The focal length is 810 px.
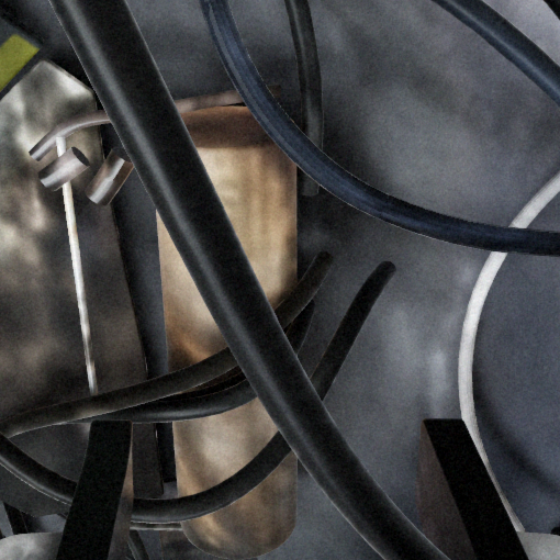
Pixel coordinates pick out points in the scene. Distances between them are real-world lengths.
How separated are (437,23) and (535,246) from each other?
0.057m

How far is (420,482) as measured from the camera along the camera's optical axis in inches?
5.98

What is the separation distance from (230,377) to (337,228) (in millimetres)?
50

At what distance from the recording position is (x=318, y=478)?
0.085 m

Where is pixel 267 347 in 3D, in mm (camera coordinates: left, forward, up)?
(1, 73, -6)

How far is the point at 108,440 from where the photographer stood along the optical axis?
0.452 ft

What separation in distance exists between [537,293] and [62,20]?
0.194 metres

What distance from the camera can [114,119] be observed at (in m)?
0.061

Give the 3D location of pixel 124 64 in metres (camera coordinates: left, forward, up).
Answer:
(0.011, 0.058, 0.016)

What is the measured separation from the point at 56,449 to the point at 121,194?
80 mm

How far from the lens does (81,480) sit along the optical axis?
12.9cm

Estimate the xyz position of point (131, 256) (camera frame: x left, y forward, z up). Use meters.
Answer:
(0.040, 0.219, 0.007)

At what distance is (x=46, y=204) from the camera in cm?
20.4

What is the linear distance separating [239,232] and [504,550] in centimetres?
8.7

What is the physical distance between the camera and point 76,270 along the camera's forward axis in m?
0.193

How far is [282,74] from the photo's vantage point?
19.7 cm

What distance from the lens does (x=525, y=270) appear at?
22.6cm

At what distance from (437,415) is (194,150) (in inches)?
7.80
